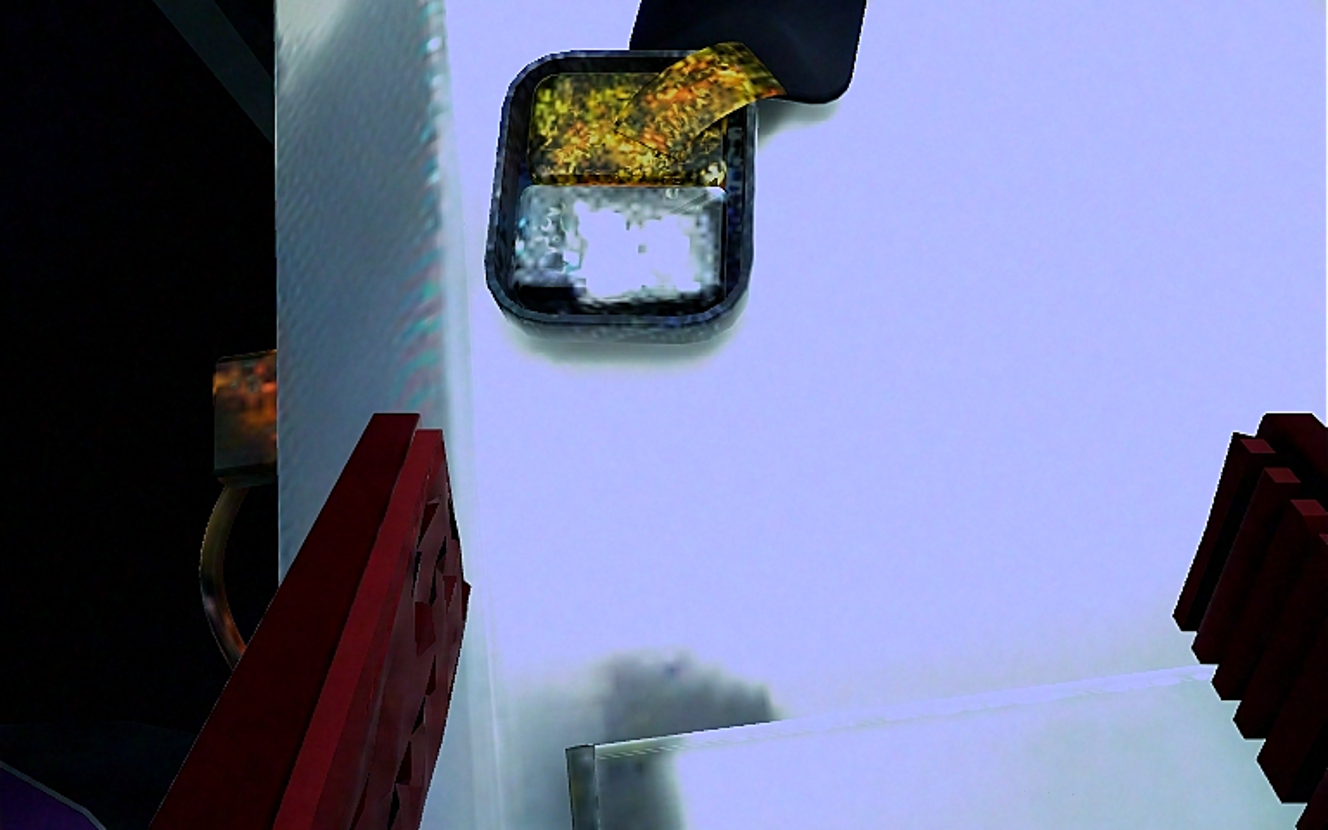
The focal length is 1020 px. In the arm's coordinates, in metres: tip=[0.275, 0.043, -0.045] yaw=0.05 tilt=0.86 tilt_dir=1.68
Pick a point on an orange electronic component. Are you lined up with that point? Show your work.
Orange electronic component: at (232, 381)
Spot straight below the gripper: (797, 586)
Error right in the picture: about -0.135 m
Error up in the picture: about 0.064 m
Picture right, in the arm's axes = (cos(yaw), sin(yaw)) = (cos(0.05), sin(0.05)) = (0.999, 0.050)
Picture up, in the arm's axes = (-sin(yaw), cos(yaw)) = (-0.050, 0.999)
Move = error right * picture right + error up * picture up = -0.135 * (0.999, 0.050) + 0.064 * (-0.050, 0.999) = (-0.138, 0.057) m
Target = tip + move = (0.275, 0.043) + (-0.138, 0.057) = (0.137, 0.100) m
Distance to move = sqrt((-0.138)^2 + 0.057^2) = 0.149 m
Lined up (within 0.02 m)? 0.149 >= 0.02, so no
